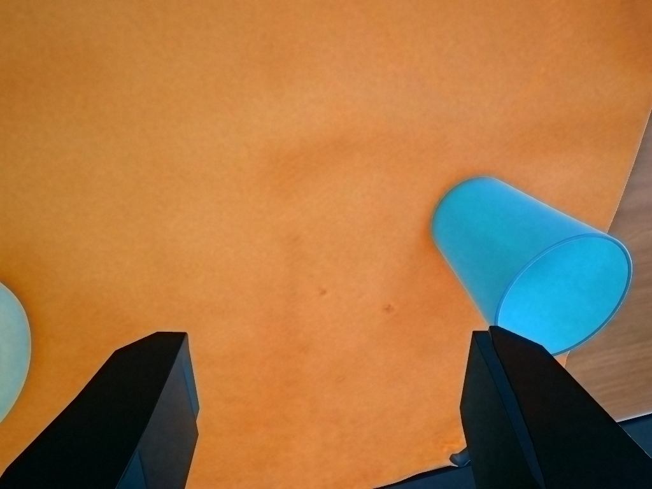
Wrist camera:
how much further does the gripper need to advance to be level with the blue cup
Moving straight along its axis, the tool tip reaches the level of the blue cup after 64 mm.
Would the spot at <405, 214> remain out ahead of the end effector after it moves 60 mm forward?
Yes
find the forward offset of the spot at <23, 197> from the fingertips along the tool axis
Projected onto the approach axis, the distance from the fingertips to the spot at <23, 197> comes to 56 mm.
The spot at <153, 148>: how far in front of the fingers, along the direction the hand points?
Looking down the gripper's axis, the fingertips are behind the spot at <153, 148> by 65 mm.
